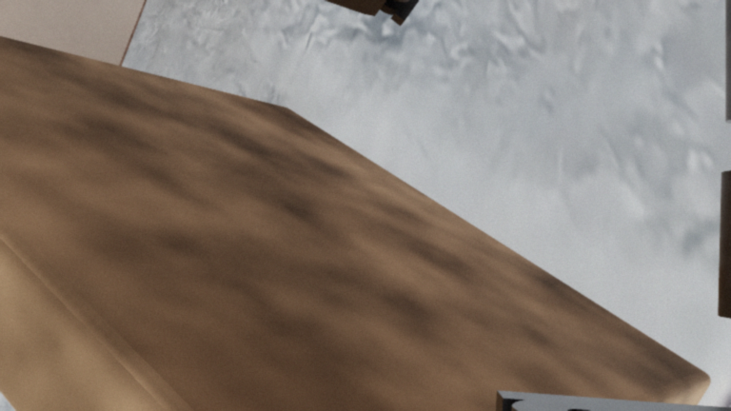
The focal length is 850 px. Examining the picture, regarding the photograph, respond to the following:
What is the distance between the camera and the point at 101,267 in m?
0.194

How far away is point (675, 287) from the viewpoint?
0.547 meters

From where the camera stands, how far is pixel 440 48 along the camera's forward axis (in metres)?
0.657

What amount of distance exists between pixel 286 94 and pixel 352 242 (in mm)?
458

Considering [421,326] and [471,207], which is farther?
[471,207]

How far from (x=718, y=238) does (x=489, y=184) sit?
0.539 feet

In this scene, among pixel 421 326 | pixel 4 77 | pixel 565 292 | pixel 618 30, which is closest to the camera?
pixel 421 326

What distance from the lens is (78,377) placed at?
0.548 ft

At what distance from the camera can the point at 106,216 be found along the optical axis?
22.3 centimetres

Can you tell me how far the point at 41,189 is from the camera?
0.723 ft

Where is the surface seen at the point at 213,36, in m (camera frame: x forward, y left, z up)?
(0.801, 0.144, 0.160)

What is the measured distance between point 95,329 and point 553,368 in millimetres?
158

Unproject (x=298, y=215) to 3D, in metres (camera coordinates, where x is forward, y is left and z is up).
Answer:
(0.304, 0.024, -0.004)

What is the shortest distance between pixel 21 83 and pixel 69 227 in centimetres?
11.9

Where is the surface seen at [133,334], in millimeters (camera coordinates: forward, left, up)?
(172, 47, -26)

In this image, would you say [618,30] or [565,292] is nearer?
[565,292]

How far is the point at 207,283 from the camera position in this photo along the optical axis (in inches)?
8.38

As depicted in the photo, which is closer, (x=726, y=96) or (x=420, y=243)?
(x=726, y=96)

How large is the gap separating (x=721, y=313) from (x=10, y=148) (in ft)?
0.626

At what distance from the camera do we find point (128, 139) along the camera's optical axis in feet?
0.974

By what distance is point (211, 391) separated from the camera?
0.542 ft

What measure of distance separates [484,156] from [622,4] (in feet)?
0.471

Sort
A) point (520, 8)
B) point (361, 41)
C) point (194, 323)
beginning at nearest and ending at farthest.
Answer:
point (194, 323), point (520, 8), point (361, 41)
